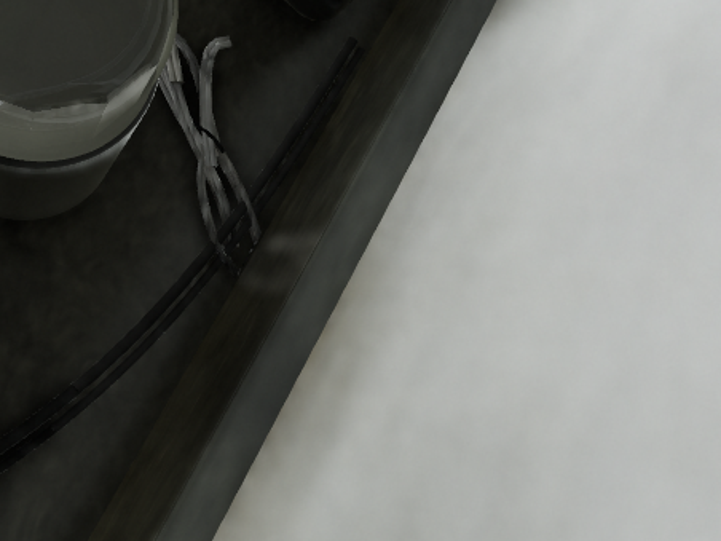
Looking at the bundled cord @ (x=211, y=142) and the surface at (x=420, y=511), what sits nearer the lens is the surface at (x=420, y=511).
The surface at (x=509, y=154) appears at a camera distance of 255 millimetres.
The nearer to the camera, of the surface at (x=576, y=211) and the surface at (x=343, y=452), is the surface at (x=576, y=211).
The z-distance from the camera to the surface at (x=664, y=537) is 126 millimetres.
